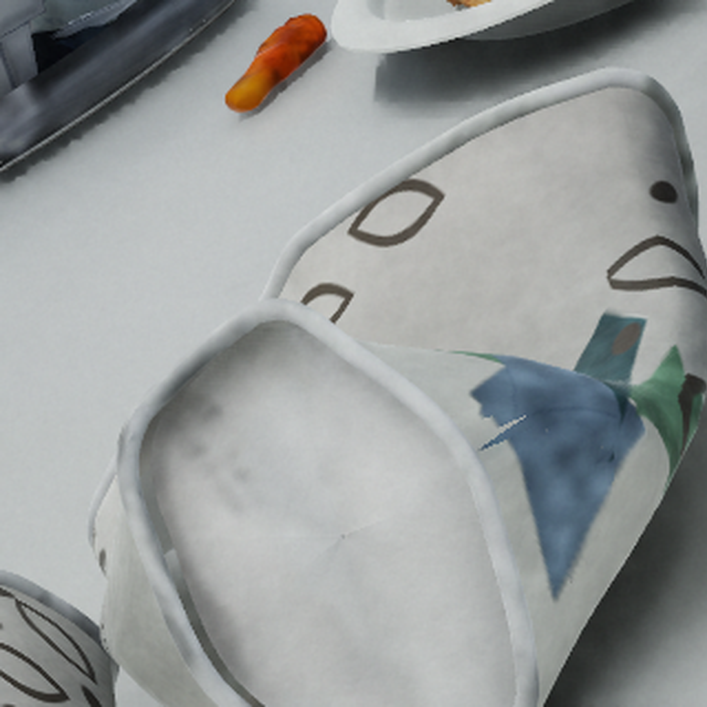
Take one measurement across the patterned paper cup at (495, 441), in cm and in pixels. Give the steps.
True size ~ 5.6 cm
Opposite edges: (254, 302), (644, 528)
Size in the image = sqrt((644 - 254)**2 + (528 - 302)**2) = 451 px
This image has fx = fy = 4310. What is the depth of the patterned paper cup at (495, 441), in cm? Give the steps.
Depth = focal length * true size / size in the image = 4310 * 5.6 / 451 = 53.5 cm
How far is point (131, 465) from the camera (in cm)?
52.8
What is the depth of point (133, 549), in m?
0.530
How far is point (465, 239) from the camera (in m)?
0.598
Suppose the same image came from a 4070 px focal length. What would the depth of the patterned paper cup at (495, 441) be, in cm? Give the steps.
Depth = focal length * true size / size in the image = 4070 * 5.6 / 451 = 50.5 cm
